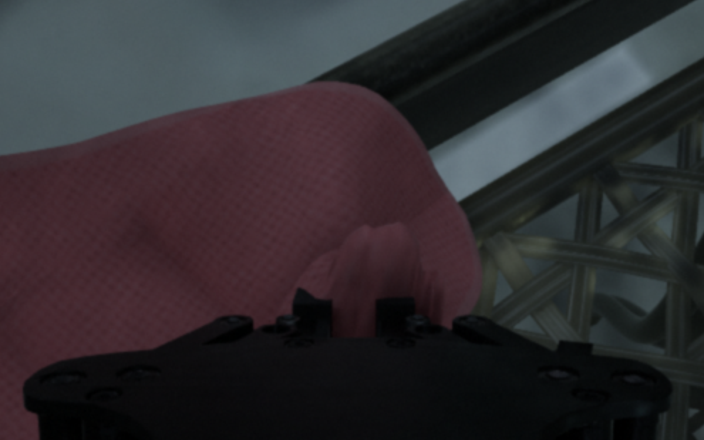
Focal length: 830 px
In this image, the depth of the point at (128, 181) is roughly 209 mm.
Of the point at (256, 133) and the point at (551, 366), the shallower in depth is the point at (551, 366).
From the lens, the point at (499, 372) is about 120 mm away.
